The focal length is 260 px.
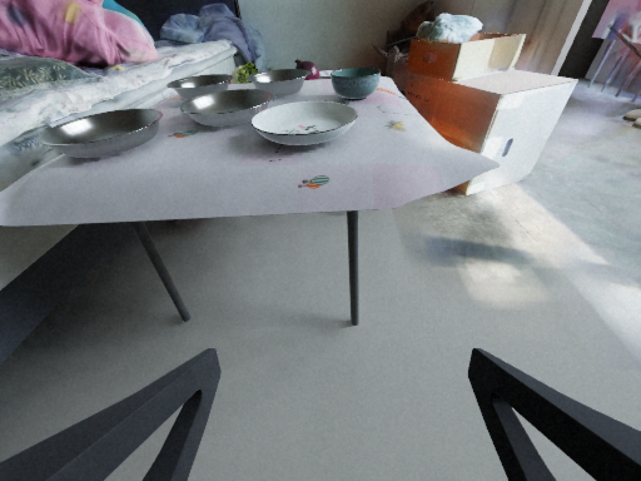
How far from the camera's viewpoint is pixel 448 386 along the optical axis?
571 millimetres

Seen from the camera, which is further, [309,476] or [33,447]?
[309,476]

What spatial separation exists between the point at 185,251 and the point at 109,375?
42.7 cm

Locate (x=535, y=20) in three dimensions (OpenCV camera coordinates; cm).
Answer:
(101.1, -103.5, 124.7)

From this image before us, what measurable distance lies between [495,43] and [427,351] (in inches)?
45.20

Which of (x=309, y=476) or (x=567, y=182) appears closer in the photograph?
(x=309, y=476)

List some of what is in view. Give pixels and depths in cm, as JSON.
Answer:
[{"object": "green ceramic bowl", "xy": [343, 82], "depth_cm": 56.3}, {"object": "white ceramic plate", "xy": [304, 118], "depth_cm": 50.5}, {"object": "steel bowl", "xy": [269, 79], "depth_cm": 72.2}, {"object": "steel dish", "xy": [220, 107], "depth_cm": 60.9}]

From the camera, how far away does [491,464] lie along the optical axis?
473mm

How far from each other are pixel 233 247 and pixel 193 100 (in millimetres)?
502

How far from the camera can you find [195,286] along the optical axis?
2.701 ft

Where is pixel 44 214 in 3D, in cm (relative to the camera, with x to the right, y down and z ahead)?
(-37.9, -3.5, 36.4)

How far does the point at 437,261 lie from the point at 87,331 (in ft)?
3.408

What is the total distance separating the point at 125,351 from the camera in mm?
674

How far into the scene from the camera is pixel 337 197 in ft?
1.109

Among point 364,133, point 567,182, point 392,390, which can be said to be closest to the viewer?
point 364,133

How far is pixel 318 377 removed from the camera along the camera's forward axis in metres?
0.600

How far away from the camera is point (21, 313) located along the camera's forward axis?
52.6 cm

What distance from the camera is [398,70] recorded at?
5.112 feet
